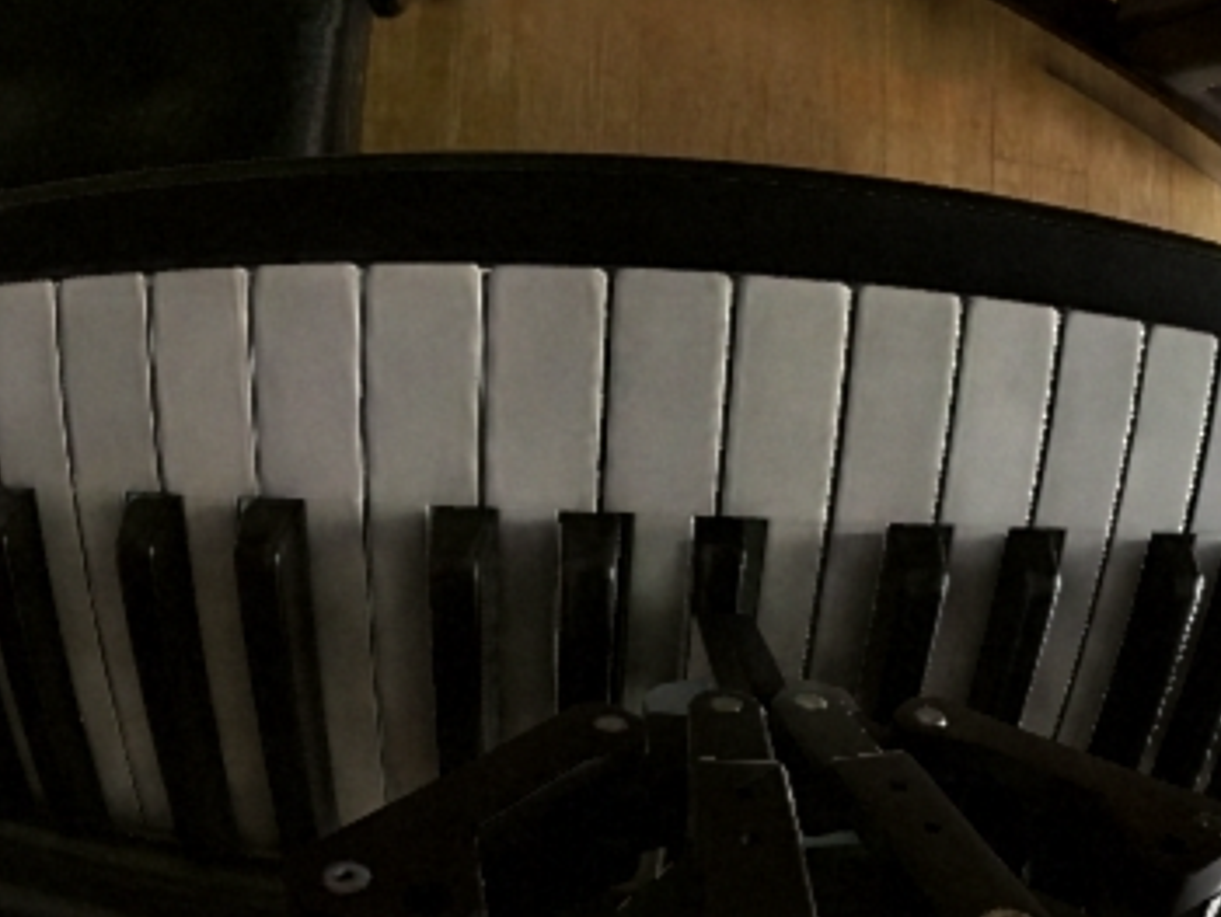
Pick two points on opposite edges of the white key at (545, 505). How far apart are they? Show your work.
Physical size ≈ 2.2 cm
Edge pixels: (484, 505), (595, 505)
Apparent size = 595 − 484 = 111 px
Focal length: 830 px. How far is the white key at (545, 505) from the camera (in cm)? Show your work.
Depth = focal length × physical size ÷ apparent size = 830 × 2.2 ÷ 111 = 16.5 cm
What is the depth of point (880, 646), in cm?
16.7
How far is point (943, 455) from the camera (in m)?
0.162
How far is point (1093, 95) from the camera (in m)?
0.796
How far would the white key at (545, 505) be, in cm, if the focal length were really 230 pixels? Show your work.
Depth = focal length × physical size ÷ apparent size = 230 × 2.2 ÷ 111 = 4.6 cm
